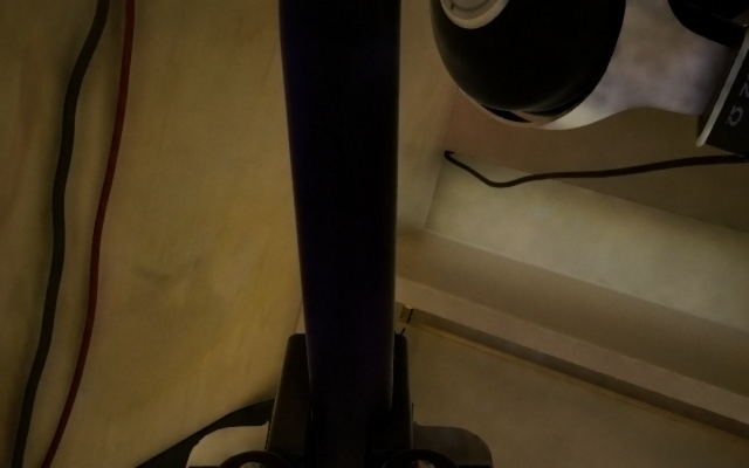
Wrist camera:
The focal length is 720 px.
Query: to reach the black cable near x=68, y=111 do the jaws go right?
Result: nope
Query: Tell me the up/down offset of the black cable near x=68, y=111 relative to the end effector's line of sight in the wrist image.
Result: up by 23 mm
Query: Along the gripper's forward direction, how far do the fingertips have left to the black cable near x=68, y=111?
Result: 147 mm
